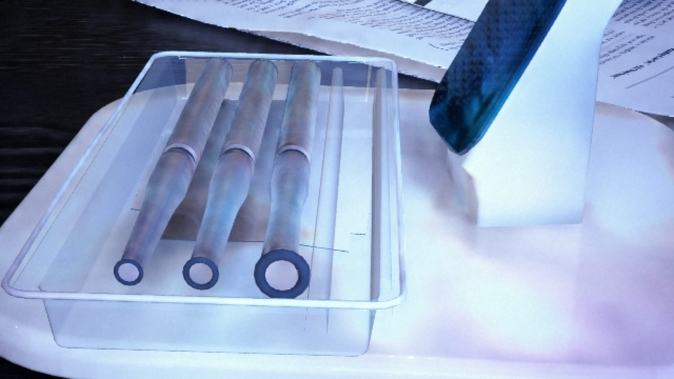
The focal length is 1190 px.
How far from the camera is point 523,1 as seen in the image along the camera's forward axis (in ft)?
0.932

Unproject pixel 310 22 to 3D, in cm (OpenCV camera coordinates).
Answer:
(-1.1, -6.5, 46.5)

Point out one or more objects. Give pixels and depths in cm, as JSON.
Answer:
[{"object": "slim grey cylinder", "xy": [241, 145], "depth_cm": 29.7}, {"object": "clear tray", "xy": [218, 318], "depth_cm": 22.6}]

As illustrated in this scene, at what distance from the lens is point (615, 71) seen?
0.427 meters

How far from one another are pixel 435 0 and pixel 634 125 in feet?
0.560

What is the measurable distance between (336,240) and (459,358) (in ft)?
0.189

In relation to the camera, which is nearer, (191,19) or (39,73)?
(39,73)

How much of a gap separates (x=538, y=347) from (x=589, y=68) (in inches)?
2.87

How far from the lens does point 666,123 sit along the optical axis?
385 mm

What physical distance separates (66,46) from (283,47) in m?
0.084

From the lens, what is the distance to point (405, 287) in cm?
22.4

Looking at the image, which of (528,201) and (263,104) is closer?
(528,201)

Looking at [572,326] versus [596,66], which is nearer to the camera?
[572,326]

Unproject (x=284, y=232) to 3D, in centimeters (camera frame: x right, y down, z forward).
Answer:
(-1.1, 0.9, 25.2)

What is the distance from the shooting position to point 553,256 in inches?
10.78

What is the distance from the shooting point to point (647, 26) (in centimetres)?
49.2

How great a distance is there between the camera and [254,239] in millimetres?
280

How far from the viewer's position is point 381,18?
49.0 centimetres
